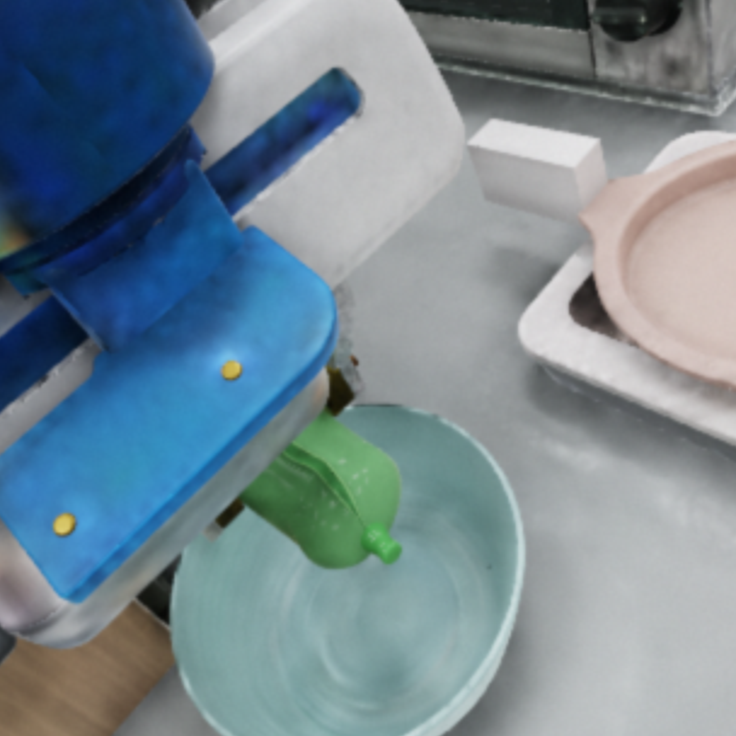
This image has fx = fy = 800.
The estimated depth of the spot at pixel 403,349 from the camera is 40.6 centimeters.
In camera coordinates, the spot at pixel 509,371 has a depth of 37.5 centimeters.
The additional distance from the camera to the spot at pixel 340,720, beyond the spot at pixel 59,66, is 16.6 centimeters.
The camera is separated from the spot at pixel 56,226 by 14.4 centimeters.
Between the spot at pixel 729,439 and the spot at pixel 211,514, the lens is nearest to the spot at pixel 211,514.
The distance of the spot at pixel 729,439 from the spot at pixel 509,371 is about 11.0 centimeters.
